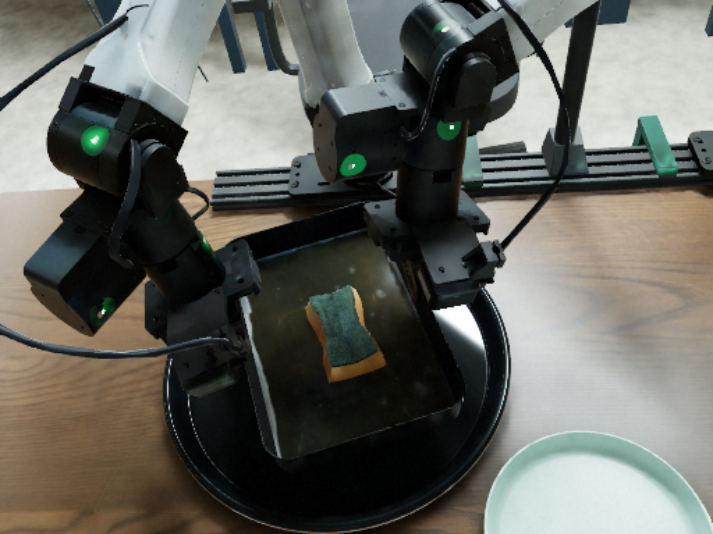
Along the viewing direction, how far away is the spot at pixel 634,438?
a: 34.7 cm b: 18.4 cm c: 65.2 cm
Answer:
c
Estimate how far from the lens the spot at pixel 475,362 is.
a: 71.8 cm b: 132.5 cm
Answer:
a
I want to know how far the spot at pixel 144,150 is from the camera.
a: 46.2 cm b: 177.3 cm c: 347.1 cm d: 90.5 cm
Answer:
a
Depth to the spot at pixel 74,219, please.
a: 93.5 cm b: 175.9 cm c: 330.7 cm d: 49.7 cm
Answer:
d
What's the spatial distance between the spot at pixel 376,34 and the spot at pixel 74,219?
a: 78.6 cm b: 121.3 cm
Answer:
b
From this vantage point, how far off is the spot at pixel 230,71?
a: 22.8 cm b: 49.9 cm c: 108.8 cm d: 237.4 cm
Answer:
d
